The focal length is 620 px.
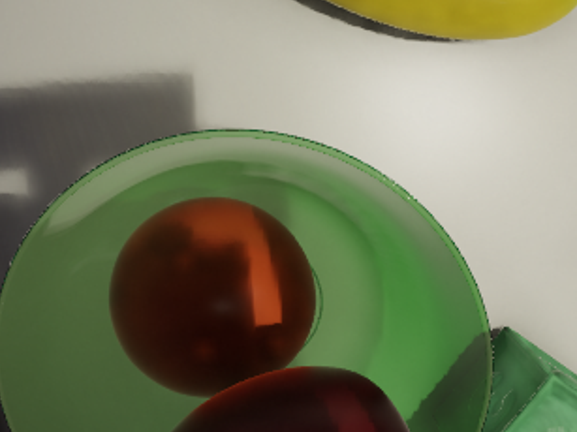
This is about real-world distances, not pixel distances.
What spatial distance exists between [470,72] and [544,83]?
3.3cm

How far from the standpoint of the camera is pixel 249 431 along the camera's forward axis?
0.128m

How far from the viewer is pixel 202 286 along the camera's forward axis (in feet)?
0.591

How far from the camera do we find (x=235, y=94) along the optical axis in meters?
0.241

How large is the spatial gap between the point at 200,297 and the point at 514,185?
0.145 meters

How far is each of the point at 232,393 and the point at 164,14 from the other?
0.515 ft

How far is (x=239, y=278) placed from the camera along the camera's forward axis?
0.183 m

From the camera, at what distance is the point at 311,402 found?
132mm

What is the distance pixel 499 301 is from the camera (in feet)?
0.848

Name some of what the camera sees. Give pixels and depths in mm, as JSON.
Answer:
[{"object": "orange toy fruit", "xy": [205, 318], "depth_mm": 180}]

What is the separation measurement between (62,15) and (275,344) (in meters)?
0.157

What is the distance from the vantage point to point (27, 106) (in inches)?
9.44

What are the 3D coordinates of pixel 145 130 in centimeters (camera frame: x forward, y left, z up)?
(24.3, 5.7, 3.5)

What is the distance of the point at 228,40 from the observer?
0.777 ft

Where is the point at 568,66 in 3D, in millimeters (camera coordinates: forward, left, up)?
(240, -119, 65)
